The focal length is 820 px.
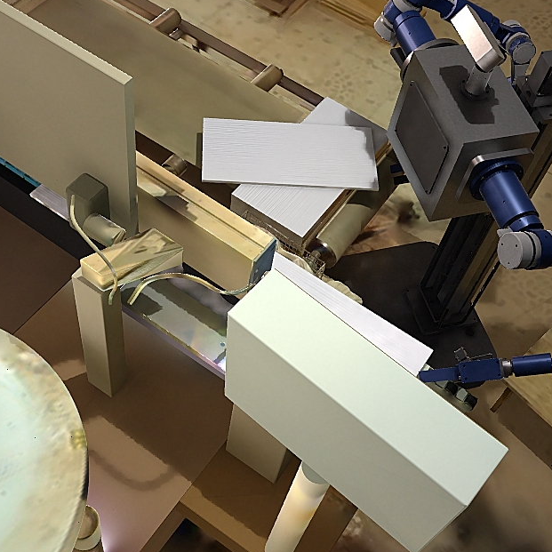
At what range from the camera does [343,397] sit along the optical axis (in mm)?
1189

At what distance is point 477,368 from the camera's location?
5.653 feet

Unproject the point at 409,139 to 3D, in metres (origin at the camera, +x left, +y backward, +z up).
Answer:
(-0.309, -1.914, 0.318)

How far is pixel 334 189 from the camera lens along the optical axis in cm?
232.9

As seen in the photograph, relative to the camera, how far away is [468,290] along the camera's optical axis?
250.0cm

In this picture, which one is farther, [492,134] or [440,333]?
[440,333]

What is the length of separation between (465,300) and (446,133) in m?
0.942

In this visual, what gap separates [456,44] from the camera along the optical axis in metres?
1.888

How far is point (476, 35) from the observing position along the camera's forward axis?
1.622 metres

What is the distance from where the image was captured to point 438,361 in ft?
8.284

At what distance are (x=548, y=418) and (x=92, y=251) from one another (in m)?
1.491

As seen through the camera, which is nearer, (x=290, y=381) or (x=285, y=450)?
(x=290, y=381)

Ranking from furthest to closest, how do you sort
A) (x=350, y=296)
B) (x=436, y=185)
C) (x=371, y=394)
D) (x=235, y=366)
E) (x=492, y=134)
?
(x=350, y=296) → (x=436, y=185) → (x=492, y=134) → (x=235, y=366) → (x=371, y=394)

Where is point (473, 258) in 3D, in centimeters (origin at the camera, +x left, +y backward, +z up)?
(-54.4, -227.4, 4.9)

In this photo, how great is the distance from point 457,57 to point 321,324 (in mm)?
873

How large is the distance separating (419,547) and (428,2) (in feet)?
4.196

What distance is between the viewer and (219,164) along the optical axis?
231.8cm

